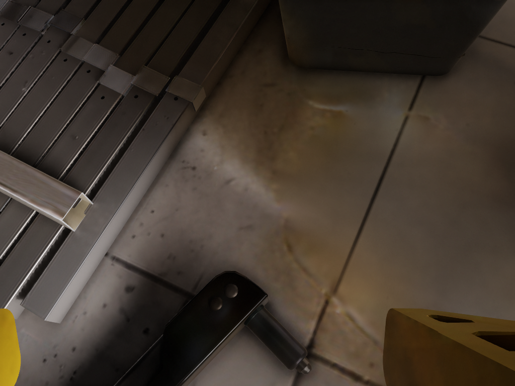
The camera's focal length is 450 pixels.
side shift to align with the angle clip at (120, 78):
left 101 mm
left or right from the fingertips to the small metal bracket at (14, 10):
left
the metal bar at (48, 51) depth from viewpoint:
388 mm
the metal bar at (48, 51) L/R of the fingertips:
left
the tube at (54, 194) left-right relation to gripper:
left
